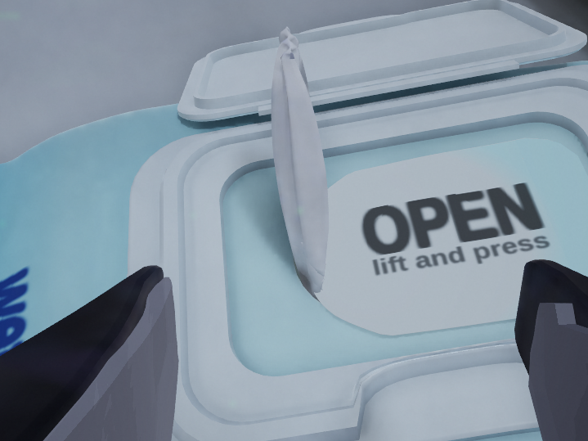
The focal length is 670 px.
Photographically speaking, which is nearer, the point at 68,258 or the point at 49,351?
the point at 49,351

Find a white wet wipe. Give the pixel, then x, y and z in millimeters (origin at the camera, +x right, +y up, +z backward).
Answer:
(301, 136), at (1, 14, -112)

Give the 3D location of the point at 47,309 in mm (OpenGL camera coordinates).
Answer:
(-53, -19, -142)

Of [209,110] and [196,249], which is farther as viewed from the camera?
[209,110]

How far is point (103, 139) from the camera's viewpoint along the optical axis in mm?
163

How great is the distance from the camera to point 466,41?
0.565 feet

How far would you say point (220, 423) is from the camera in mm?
110

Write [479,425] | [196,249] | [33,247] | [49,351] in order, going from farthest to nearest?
[33,247] → [196,249] → [479,425] → [49,351]

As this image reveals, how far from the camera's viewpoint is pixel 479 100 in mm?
145

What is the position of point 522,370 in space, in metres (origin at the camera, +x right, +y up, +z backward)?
(0.038, -0.025, -0.111)

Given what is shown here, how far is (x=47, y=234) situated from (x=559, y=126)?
11.6cm

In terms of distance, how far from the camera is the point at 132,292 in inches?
2.36

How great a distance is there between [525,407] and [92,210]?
98 millimetres

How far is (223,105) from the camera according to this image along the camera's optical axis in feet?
0.509

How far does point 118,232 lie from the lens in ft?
0.467

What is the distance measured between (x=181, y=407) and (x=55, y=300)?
46 millimetres

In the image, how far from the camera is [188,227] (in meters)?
0.136

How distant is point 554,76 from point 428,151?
0.105 feet
